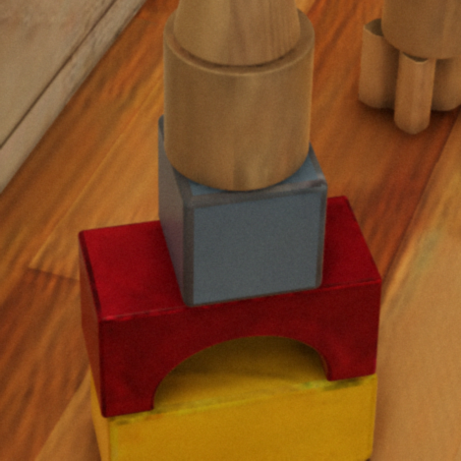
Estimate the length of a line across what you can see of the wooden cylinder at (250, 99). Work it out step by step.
True size: about 2.9 cm
Edges: (164, 99), (311, 99)
Size in pixels = 311 - 164 = 147 px
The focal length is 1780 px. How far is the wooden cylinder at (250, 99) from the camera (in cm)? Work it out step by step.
Depth = focal length * true size / size in pixels = 1780 * 2.9 / 147 = 35.1 cm
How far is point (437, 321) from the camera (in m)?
0.450
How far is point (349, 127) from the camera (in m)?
0.513
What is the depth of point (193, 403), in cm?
38.4
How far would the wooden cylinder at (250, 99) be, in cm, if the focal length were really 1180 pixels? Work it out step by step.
Depth = focal length * true size / size in pixels = 1180 * 2.9 / 147 = 23.3 cm
